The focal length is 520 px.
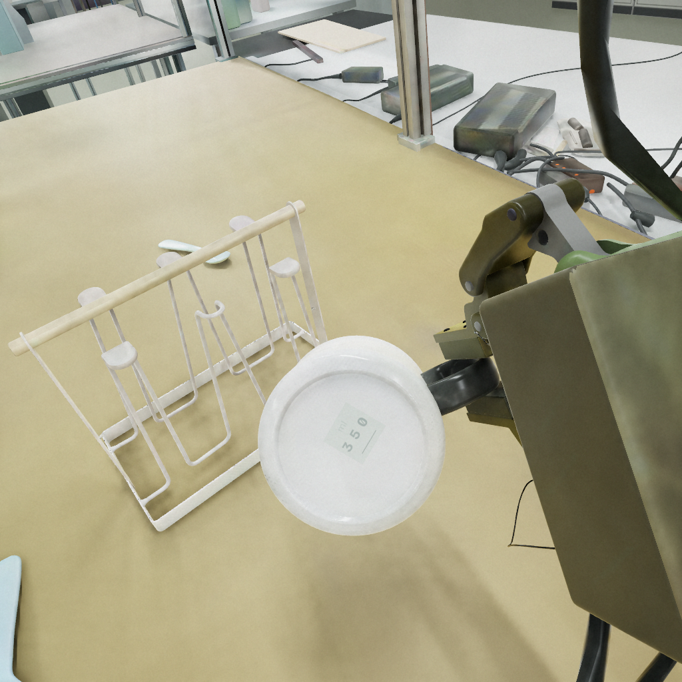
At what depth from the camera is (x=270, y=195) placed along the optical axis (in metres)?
0.90

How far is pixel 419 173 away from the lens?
2.847 feet

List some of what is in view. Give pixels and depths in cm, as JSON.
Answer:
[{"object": "flat beige board", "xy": [344, 40], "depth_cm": 181.8}, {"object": "power supply", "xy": [507, 105], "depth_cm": 96.5}, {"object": "small adapter", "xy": [349, 75], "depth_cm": 140.5}, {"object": "white cup rack", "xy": [96, 304], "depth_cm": 37.1}]

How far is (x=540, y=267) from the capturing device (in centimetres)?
61.7

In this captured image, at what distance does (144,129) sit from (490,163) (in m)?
0.91

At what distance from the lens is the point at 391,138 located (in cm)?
101.1

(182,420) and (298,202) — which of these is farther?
(182,420)

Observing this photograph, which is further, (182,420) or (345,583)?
(182,420)

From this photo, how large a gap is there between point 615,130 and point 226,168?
1.03 metres

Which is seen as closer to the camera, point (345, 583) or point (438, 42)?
point (345, 583)

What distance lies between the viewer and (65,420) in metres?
0.54

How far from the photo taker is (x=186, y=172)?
104.3 cm

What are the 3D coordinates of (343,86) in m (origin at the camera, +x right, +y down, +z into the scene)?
(0.006, -0.694, 1.408)

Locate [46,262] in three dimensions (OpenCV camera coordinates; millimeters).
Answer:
(-475, -127, 834)

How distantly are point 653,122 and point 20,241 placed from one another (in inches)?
44.91

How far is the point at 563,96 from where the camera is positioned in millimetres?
1085

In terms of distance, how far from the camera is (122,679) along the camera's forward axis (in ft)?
1.13

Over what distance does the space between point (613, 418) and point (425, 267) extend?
22.57 inches
